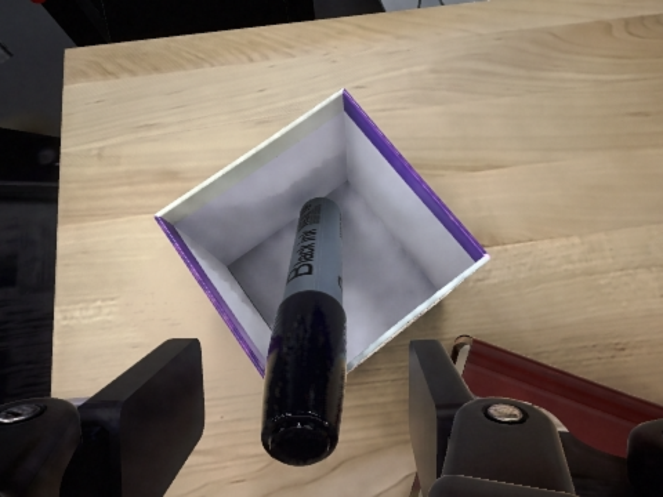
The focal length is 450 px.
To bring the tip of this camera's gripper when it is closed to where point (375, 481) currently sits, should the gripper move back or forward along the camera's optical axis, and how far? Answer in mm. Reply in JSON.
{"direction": "forward", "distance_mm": 101}

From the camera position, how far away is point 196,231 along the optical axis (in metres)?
0.180

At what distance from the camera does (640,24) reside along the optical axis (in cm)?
25.9

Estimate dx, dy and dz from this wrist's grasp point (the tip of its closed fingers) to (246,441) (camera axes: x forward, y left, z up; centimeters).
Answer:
(10.9, 3.3, -6.0)

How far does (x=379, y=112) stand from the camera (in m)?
0.252

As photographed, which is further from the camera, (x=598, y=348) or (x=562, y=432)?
(x=598, y=348)

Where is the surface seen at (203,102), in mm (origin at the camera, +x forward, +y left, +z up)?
(260, 72, 82)

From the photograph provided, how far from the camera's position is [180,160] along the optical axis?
0.251 meters

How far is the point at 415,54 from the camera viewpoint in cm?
26.1

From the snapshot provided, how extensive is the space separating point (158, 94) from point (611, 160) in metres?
0.254

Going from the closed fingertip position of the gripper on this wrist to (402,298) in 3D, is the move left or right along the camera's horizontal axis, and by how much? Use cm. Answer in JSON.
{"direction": "right", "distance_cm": 4.1}

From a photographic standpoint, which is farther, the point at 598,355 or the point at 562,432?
the point at 598,355

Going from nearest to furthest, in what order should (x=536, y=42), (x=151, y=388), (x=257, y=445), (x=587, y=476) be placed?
(x=587, y=476) < (x=151, y=388) < (x=257, y=445) < (x=536, y=42)

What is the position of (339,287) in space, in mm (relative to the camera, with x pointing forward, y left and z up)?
(156, -3, -14)

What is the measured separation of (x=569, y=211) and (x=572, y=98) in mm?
68

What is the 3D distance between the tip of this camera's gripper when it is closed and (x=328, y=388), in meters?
0.010

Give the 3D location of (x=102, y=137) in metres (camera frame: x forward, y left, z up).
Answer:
(0.257, 0.126, 0.062)

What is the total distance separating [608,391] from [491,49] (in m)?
0.194

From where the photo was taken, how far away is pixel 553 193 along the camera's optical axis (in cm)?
23.5

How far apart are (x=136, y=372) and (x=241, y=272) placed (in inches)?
5.95

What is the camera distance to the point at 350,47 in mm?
264

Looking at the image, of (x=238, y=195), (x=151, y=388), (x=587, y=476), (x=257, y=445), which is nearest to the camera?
(x=587, y=476)

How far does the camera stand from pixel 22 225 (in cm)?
120.1

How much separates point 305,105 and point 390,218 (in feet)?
0.293

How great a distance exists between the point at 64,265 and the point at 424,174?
193 millimetres

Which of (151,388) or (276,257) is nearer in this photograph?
(151,388)

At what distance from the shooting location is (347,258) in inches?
9.00
